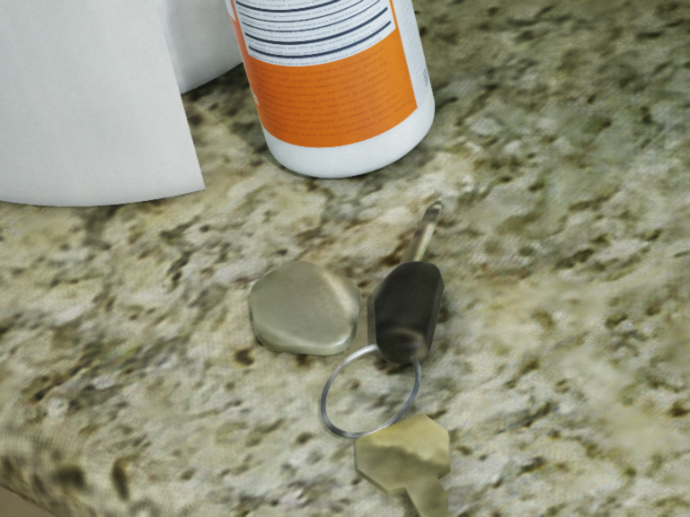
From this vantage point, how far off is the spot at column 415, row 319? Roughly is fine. About 0.62 m.
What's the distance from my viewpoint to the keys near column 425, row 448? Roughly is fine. About 0.59 m.
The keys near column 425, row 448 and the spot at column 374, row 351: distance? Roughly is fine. About 0.04 m.
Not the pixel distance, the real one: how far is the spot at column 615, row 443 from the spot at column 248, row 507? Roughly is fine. About 0.09 m.
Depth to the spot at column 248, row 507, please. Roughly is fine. About 0.59 m.
